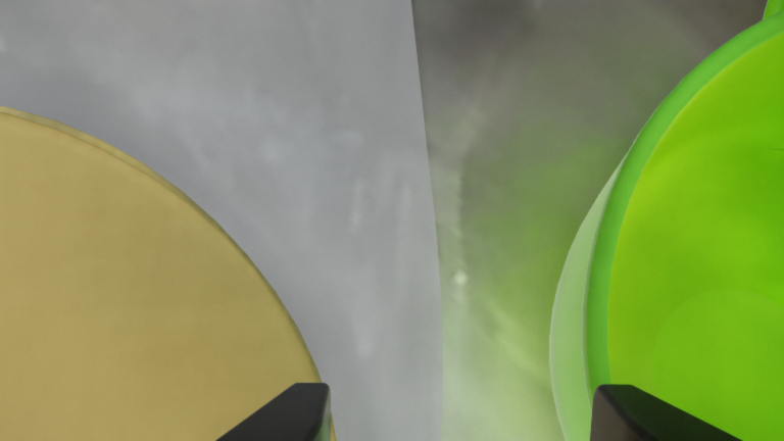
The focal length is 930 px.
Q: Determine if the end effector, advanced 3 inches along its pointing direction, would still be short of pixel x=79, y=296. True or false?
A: False.
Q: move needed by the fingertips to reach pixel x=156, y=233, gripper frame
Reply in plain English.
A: Travel 1.9 inches left, 0.2 inches up and 2.4 inches forward.
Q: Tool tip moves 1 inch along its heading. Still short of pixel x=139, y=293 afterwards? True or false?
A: True.
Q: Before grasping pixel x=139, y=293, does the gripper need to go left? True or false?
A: True.
